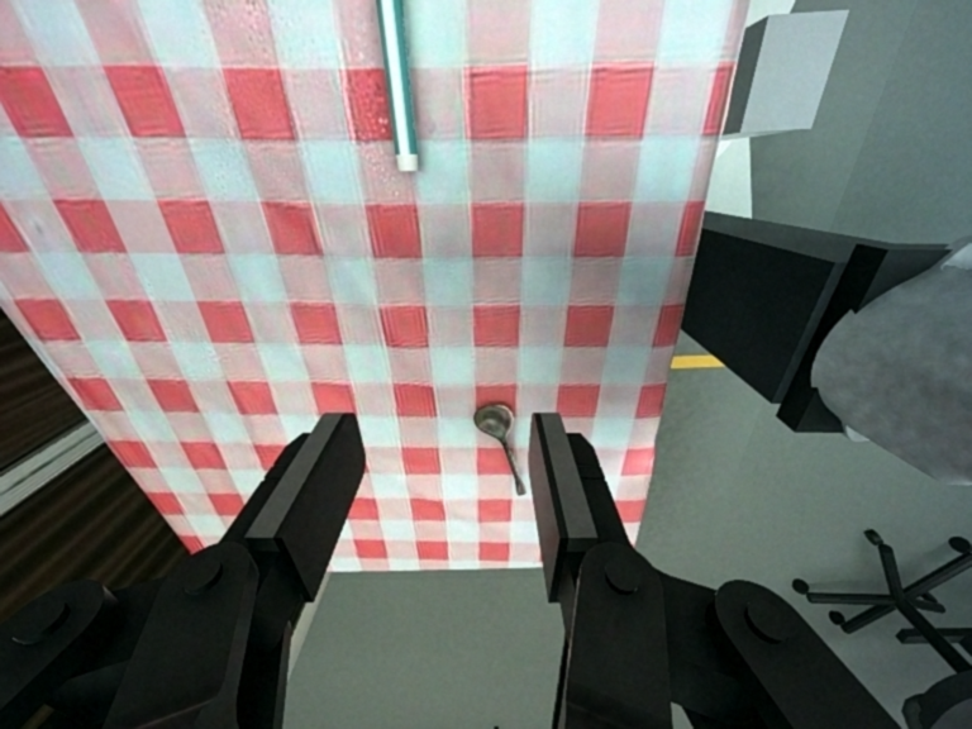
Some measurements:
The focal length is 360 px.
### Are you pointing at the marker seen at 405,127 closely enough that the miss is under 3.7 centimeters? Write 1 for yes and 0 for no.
0

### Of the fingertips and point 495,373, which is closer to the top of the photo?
Point 495,373

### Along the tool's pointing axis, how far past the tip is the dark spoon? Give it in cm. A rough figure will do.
21 centimeters

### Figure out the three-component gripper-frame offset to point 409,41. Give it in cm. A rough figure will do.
4 centimeters to the left; 13 centimeters up; 23 centimeters forward

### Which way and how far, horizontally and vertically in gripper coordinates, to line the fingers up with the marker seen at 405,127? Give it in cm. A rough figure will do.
4 centimeters to the left; 8 centimeters up

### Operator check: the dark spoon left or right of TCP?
Right

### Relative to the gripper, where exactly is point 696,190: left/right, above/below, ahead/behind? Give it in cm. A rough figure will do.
17 centimeters to the right; 4 centimeters up; 23 centimeters forward

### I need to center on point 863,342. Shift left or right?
Right

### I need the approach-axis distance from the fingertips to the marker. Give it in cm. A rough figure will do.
22 centimeters

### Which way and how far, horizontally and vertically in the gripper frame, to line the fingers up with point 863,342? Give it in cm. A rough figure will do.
31 centimeters to the right; 6 centimeters down

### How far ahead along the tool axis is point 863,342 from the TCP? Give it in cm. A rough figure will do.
18 centimeters

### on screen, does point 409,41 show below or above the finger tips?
Above

